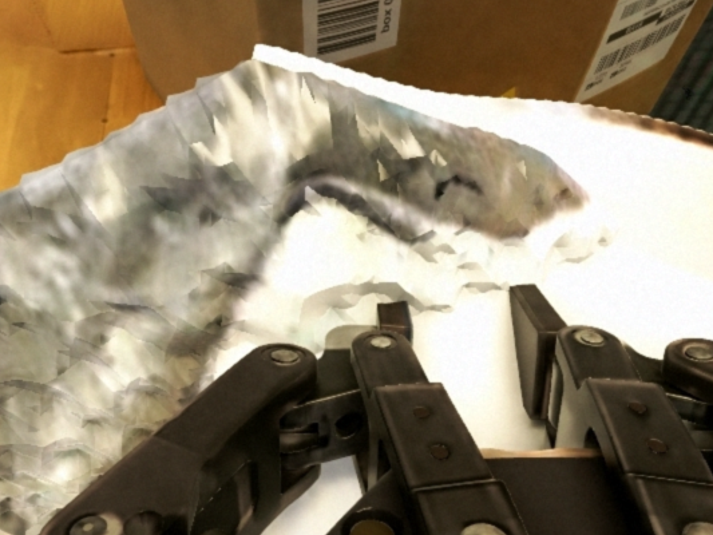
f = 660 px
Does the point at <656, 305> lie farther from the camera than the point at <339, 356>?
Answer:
yes
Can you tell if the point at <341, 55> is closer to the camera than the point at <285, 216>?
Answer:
no
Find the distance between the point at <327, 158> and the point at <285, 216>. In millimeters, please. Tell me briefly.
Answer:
The point at <327, 158> and the point at <285, 216> are 14 millimeters apart.
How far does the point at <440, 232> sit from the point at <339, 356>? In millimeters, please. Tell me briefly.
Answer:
Straight-line distance, the point at <339, 356> to the point at <440, 232>: 36 millimeters.
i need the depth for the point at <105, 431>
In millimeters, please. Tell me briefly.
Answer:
The point at <105, 431> is at a depth of 141 millimeters.
